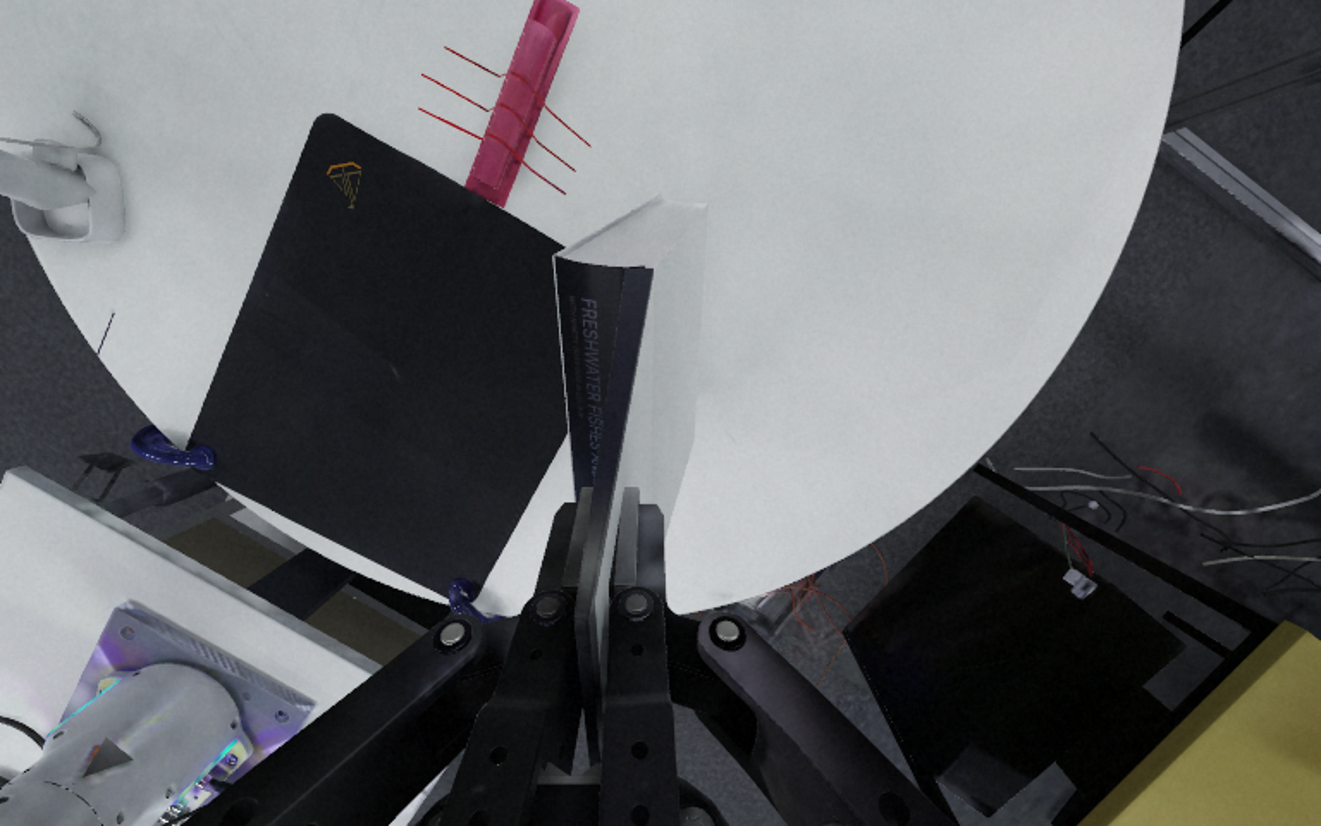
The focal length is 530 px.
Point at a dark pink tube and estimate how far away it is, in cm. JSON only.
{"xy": [496, 171], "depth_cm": 52.0}
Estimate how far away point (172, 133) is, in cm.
54.0
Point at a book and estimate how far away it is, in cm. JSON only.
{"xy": [635, 286], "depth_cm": 23.7}
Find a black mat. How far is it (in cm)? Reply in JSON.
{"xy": [384, 353], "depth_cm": 58.2}
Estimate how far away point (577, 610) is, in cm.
9.3
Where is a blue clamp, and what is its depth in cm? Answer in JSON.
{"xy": [143, 444], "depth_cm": 58.5}
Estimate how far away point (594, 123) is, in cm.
53.2
